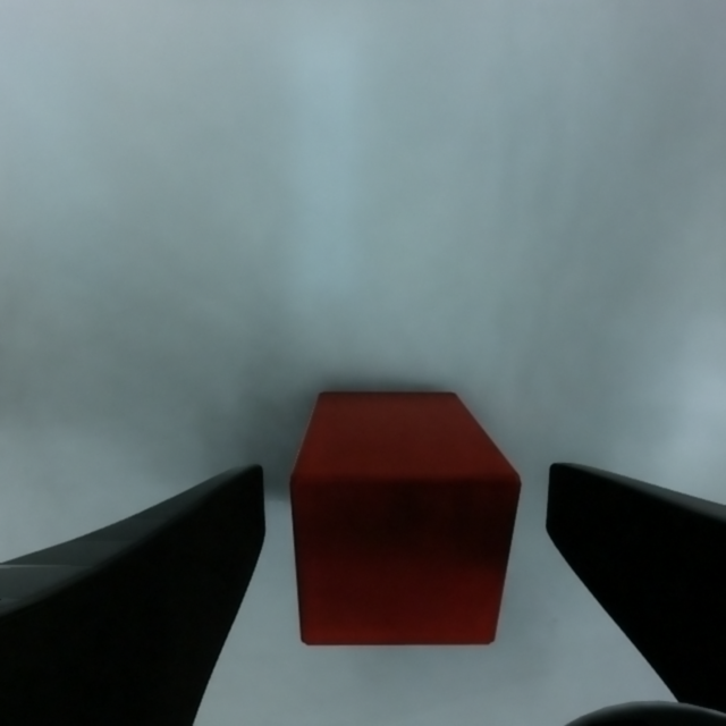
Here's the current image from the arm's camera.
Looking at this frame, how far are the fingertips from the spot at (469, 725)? 17.6 cm
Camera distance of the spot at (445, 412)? 9.6 cm
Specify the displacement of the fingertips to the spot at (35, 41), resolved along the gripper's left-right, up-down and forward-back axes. 9.9 cm to the left, then 12.4 cm up, then 1.0 cm forward
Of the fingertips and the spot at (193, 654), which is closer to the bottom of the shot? the spot at (193, 654)
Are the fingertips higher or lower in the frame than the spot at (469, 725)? higher
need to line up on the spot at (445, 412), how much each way 1.3 cm to the right, then 2.3 cm up
